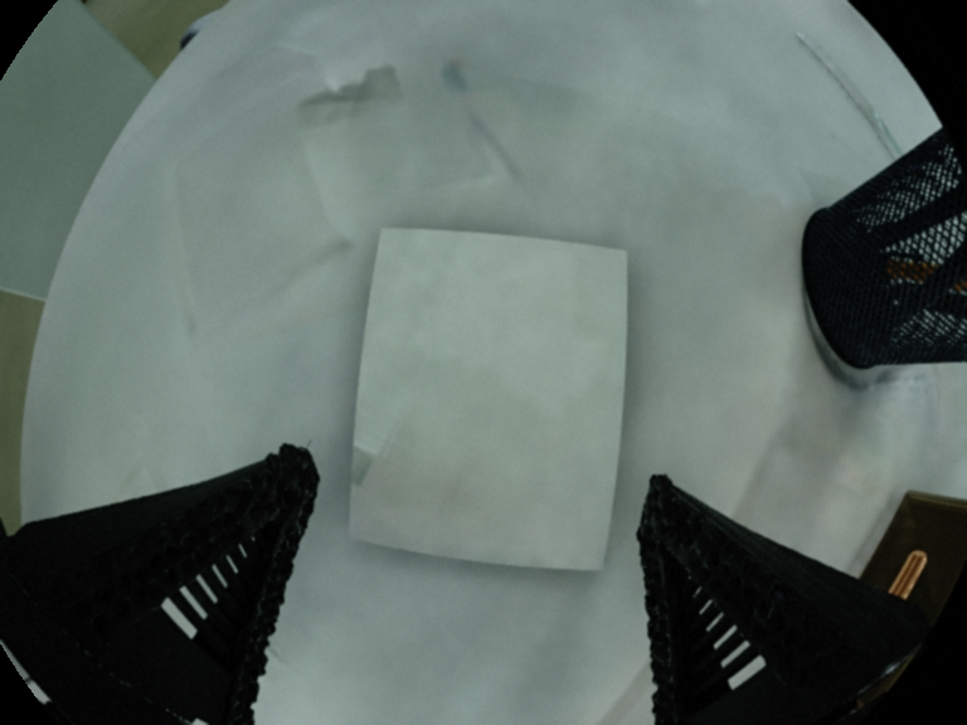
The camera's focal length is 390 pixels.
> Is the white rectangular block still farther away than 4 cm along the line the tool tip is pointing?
No
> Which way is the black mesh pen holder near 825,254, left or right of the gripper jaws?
Right
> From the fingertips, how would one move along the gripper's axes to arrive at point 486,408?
0.1 cm right; 1.3 cm up; 1.9 cm forward
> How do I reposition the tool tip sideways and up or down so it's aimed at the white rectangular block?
0.5 cm right; 1.3 cm up
